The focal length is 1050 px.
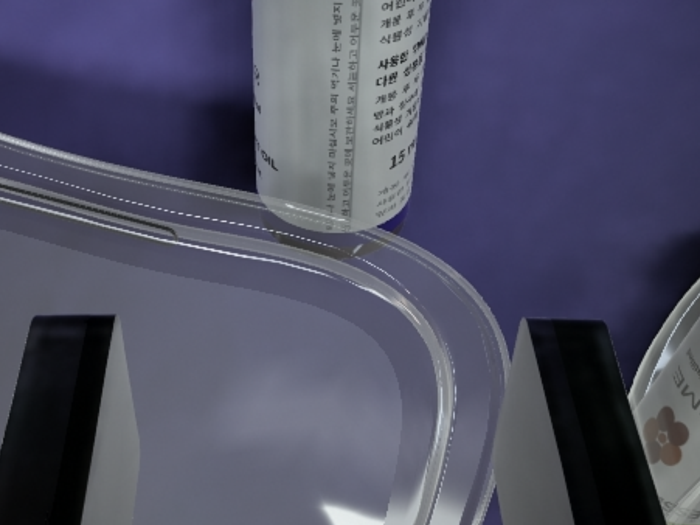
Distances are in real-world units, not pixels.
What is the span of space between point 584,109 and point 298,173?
5.2cm

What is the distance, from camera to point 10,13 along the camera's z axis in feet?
0.51

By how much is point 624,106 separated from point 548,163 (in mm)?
16

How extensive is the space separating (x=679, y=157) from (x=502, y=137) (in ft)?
0.10

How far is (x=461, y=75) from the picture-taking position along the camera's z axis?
16.6 cm

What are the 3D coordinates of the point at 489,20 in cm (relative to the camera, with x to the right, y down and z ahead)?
(2.1, -3.6, 15.9)

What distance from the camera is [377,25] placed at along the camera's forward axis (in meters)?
0.13

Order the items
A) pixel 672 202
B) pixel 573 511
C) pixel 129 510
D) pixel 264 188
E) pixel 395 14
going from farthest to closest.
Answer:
1. pixel 672 202
2. pixel 264 188
3. pixel 395 14
4. pixel 129 510
5. pixel 573 511

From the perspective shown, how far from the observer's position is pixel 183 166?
17.6 centimetres

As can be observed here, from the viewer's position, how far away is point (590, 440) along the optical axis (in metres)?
0.08

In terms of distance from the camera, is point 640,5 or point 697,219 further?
point 697,219

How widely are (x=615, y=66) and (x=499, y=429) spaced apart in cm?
8.2

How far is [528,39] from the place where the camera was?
0.531ft

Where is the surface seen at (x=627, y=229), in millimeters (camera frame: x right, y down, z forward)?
(49, -6, 189)

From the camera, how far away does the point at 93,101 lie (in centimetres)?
16.6

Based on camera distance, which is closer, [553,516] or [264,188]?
[553,516]

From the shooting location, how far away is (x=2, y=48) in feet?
0.52

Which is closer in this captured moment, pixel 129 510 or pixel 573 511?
pixel 573 511

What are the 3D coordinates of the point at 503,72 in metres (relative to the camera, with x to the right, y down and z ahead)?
(0.024, -0.030, 0.166)

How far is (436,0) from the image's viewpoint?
15.7 cm

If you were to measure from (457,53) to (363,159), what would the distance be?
0.03 m

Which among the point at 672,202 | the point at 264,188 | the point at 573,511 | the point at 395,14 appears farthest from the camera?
the point at 672,202
